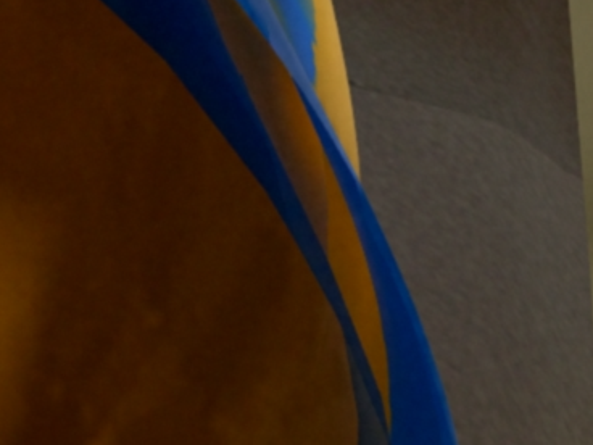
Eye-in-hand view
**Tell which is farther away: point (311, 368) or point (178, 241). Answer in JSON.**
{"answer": "point (178, 241)"}

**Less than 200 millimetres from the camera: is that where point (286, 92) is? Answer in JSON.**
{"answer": true}

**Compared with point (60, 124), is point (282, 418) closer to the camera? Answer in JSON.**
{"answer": true}

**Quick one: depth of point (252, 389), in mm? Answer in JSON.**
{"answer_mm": 188}

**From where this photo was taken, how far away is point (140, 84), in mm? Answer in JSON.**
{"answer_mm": 236}

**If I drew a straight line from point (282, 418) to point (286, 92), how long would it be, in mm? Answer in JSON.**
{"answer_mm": 61}

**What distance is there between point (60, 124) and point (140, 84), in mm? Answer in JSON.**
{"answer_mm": 27}

